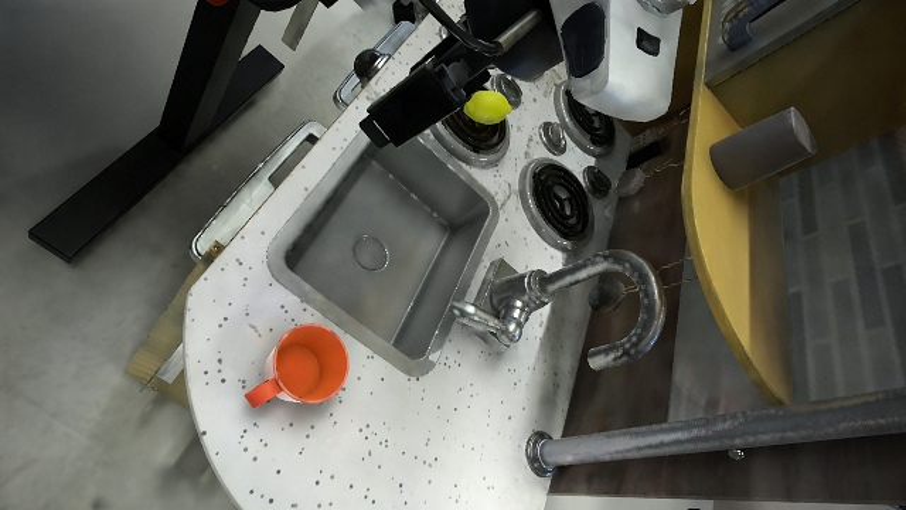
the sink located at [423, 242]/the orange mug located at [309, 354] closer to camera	the orange mug
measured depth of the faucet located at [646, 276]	41.5 centimetres
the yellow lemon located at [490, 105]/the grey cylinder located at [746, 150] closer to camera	the grey cylinder
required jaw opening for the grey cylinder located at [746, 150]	4.2 centimetres
